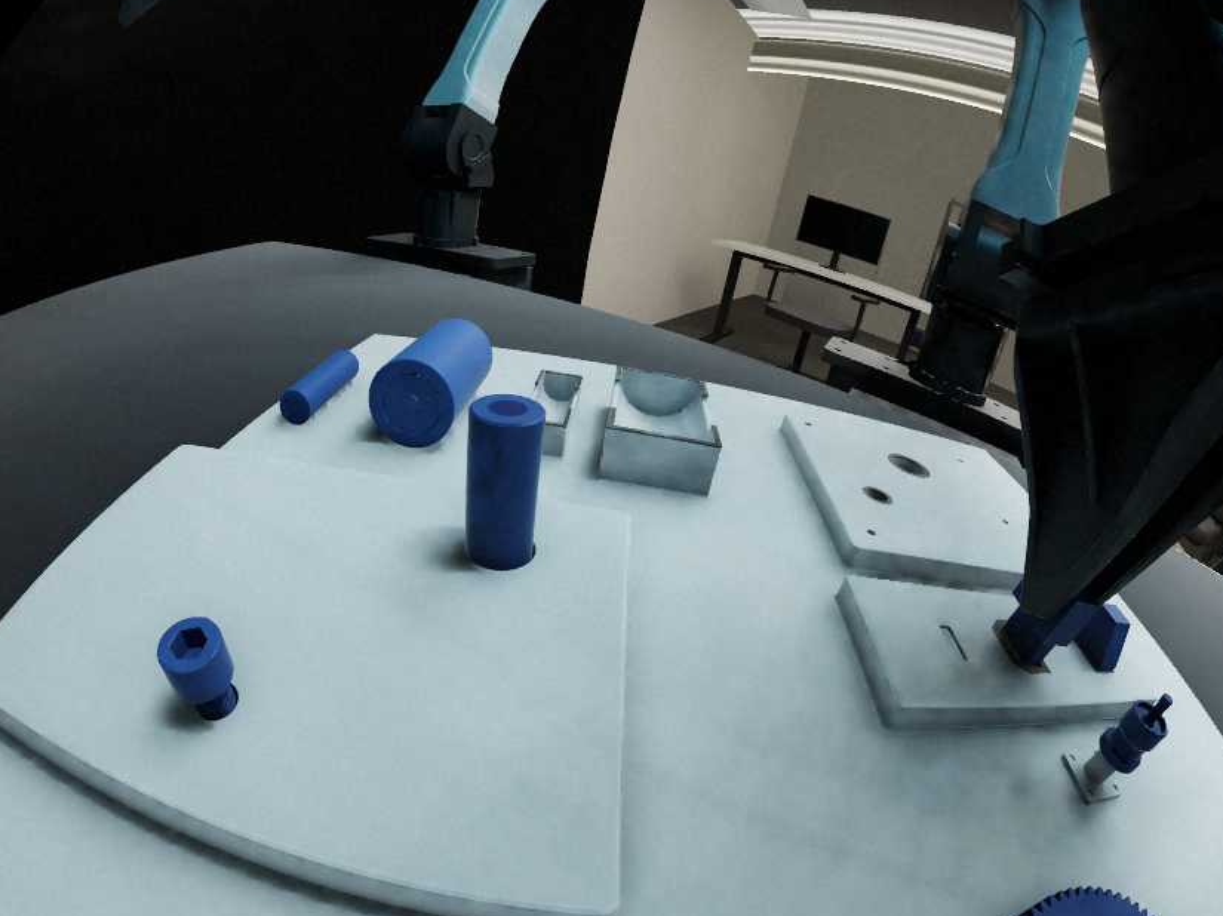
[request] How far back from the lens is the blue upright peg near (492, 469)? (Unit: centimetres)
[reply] About 10.8cm.
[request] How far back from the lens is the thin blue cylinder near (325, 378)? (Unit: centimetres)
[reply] About 19.0cm.
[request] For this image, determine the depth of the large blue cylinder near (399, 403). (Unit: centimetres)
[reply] About 17.5cm.
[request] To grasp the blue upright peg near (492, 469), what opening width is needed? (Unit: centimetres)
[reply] About 1.6cm.
